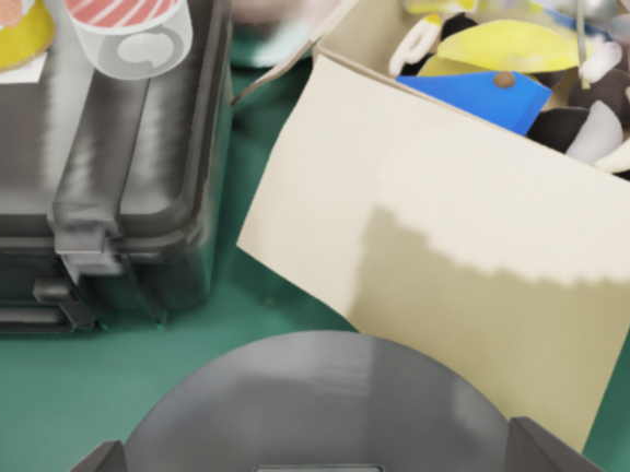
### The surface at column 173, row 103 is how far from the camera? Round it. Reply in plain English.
Looks like 37 cm.

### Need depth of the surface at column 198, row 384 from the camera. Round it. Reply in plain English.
Its depth is about 20 cm.

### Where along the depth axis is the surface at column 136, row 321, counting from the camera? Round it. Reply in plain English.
Looks like 43 cm.

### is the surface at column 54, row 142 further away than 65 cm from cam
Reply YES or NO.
NO.

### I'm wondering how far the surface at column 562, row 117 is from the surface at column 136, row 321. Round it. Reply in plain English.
Estimated: 32 cm.

